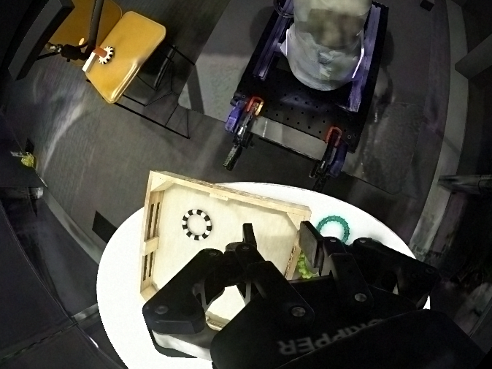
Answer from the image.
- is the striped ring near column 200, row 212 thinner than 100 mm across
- Yep.
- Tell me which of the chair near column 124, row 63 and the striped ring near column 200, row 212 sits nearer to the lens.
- The striped ring.
